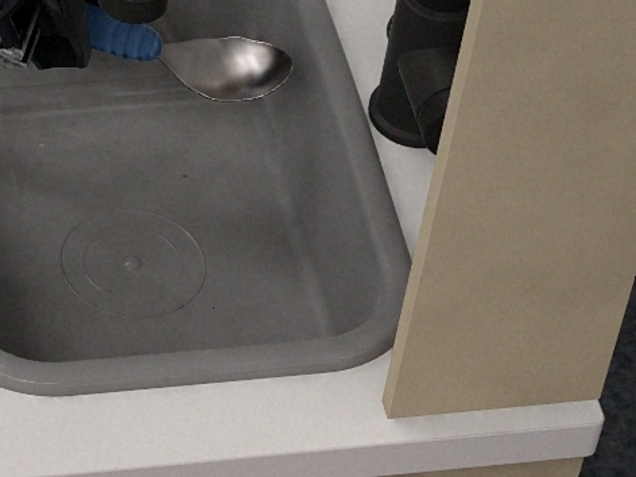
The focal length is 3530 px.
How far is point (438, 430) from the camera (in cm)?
125.7
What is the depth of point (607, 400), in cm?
213.1
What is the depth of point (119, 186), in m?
1.415
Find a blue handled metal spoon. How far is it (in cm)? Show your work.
Pixel: (209, 77)
Edges: (90, 38), (286, 81)
Apparent span = √((286 − 90)² + (81 − 38)²) = 201 px
Actual span ≈ 7.8 cm
Distance = focal length × actual span / apparent span = 3530 × 7.8 / 201 = 137.0 cm
